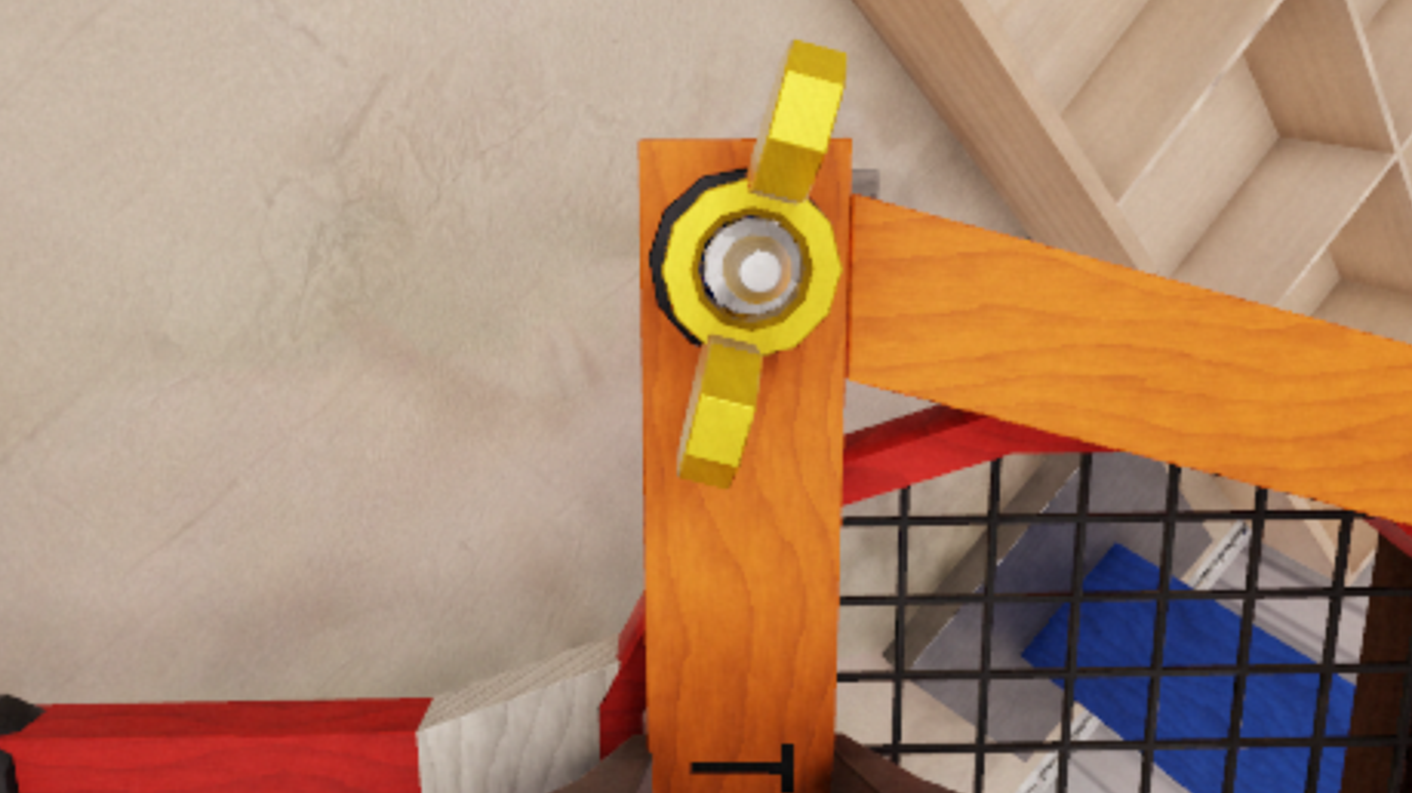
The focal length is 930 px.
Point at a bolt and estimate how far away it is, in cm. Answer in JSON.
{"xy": [770, 272], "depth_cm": 10.6}
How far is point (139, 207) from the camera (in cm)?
22.2
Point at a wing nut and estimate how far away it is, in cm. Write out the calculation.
Location: (792, 127)
Endpoints: (698, 482), (808, 43)
Size in pixels = √((808 − 698)² + (482 − 43)²) = 453 px
Physical size ≈ 4.9 cm
Distance = focal length × physical size / size in pixels = 930 × 4.9 / 453 = 10.1 cm
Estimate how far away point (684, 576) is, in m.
0.142
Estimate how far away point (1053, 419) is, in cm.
13.8
